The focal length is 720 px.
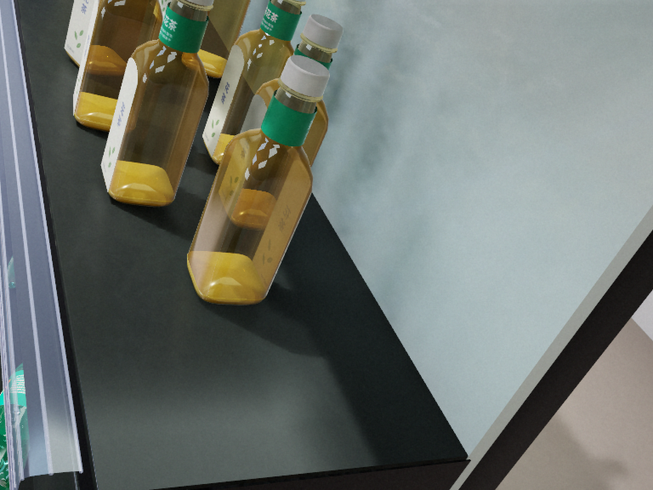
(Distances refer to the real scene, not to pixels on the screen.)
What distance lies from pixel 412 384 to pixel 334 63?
35.5 cm

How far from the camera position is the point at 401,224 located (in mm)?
629

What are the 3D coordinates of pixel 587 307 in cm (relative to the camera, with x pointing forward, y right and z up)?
(46.1, 16.9, -4.1)

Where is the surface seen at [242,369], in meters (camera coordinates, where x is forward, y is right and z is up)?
(0.518, -0.060, -0.089)

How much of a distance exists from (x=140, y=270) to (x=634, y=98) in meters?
0.373

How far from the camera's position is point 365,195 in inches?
26.88

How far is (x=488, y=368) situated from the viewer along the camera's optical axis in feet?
1.713

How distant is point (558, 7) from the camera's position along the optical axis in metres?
0.491

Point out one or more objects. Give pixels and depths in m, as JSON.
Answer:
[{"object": "tea bottle", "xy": [149, 166], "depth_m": 0.605}]

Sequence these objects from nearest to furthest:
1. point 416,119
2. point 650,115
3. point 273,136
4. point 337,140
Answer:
1. point 650,115
2. point 273,136
3. point 416,119
4. point 337,140

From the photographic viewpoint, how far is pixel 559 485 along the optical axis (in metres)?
2.178

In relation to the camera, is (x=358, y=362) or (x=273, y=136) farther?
(x=358, y=362)

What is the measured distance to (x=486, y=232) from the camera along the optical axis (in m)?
0.535

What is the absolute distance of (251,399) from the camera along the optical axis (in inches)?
19.60

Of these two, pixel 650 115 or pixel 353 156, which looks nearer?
pixel 650 115

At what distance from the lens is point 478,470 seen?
1.833 ft

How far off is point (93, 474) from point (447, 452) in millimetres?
250

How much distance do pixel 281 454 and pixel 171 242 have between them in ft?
0.722
